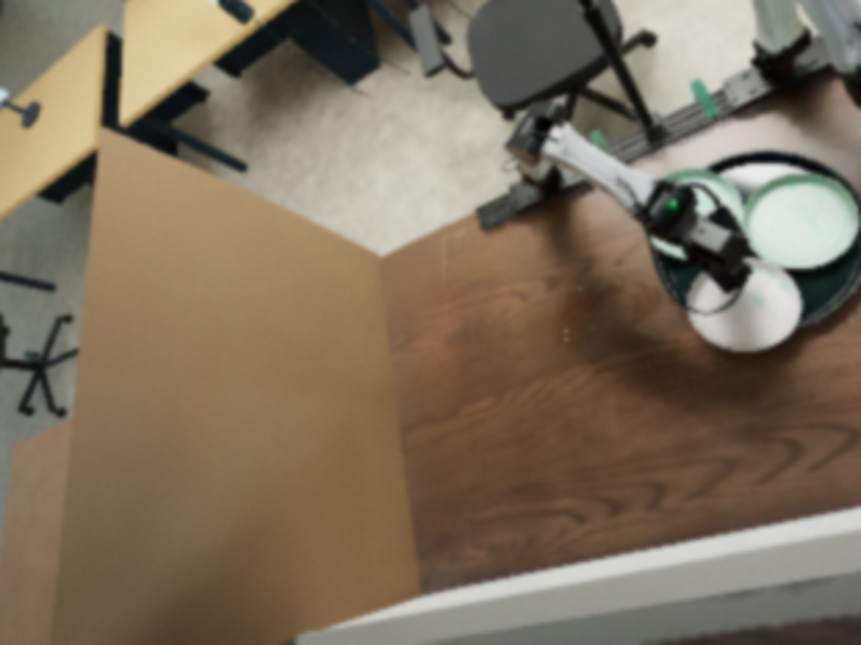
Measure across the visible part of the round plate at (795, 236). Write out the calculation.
Physical span ≈ 18.2 cm
Edges: (800, 172), (800, 267)
Span in pixels = 267 - 172 = 95 px
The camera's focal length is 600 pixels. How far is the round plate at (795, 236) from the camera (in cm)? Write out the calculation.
Depth = focal length * physical span / span in pixels = 600 * 18.2 / 95 = 114.9 cm
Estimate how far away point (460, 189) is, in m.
2.482
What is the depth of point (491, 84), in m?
1.938
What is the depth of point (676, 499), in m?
1.088
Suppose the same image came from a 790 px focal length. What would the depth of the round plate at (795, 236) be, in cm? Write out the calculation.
Depth = focal length * physical span / span in pixels = 790 * 18.2 / 95 = 151.3 cm
